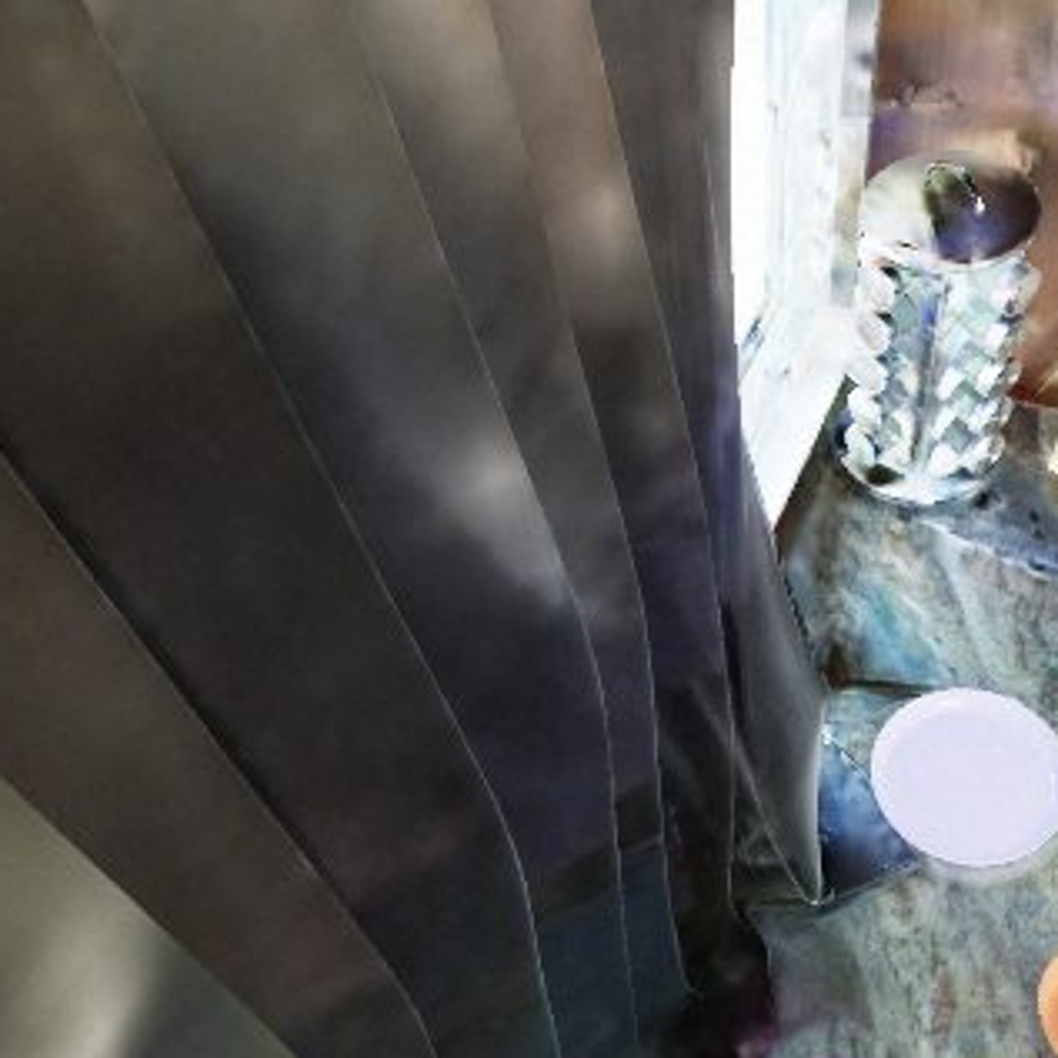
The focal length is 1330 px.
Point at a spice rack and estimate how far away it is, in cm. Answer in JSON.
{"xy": [989, 225], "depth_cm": 119.7}
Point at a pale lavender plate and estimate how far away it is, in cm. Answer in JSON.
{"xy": [982, 749], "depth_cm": 128.6}
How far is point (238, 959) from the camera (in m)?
0.53
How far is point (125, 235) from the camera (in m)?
0.33
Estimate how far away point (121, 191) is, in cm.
32.1
